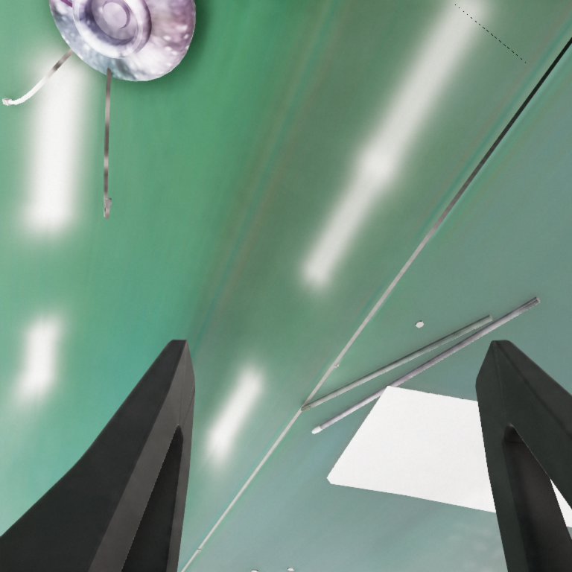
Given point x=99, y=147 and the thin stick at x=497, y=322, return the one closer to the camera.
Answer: Point x=99, y=147
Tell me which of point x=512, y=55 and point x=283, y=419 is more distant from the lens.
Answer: Point x=283, y=419
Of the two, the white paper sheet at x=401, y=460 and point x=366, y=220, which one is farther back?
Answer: The white paper sheet at x=401, y=460
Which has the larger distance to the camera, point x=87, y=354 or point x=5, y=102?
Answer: Point x=87, y=354
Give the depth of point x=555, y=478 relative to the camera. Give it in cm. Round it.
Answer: 8 centimetres
